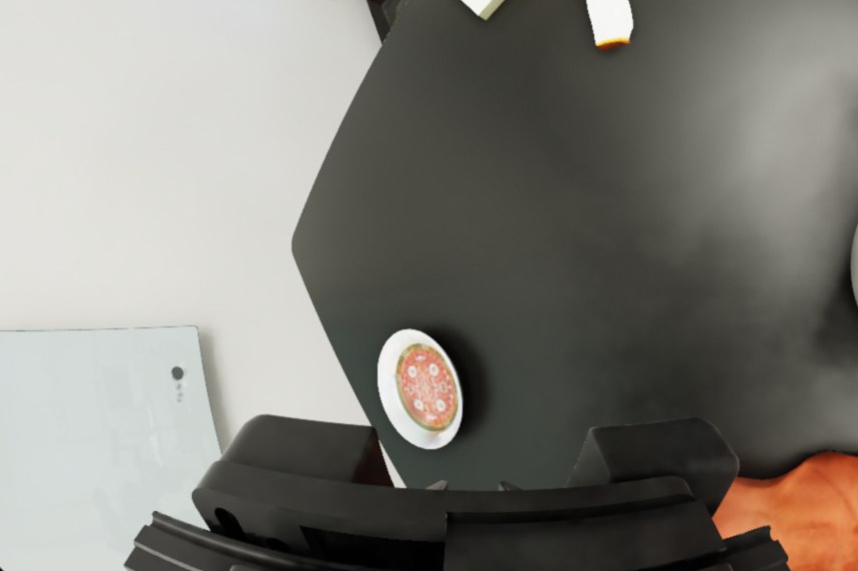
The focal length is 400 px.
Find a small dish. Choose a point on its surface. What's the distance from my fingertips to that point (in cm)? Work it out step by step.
Where the fingertips would meet: pixel (473, 489), depth ≈ 14.3 cm
Small dish: pixel (435, 405), depth ≈ 26.6 cm
Ahead = object depth - fingertip depth = 26.6 - 14.3 = 12.3 cm
Right of the fingertips ≈ -2.3 cm
Down from the fingertips ≈ 0.7 cm
Straight-line distance = √(ahead² + right² + down²) = √(12.3² + (-2.3)² + 0.7²) = 12.5 cm
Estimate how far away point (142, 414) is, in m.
0.441
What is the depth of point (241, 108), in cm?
85.0
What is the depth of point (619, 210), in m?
0.184
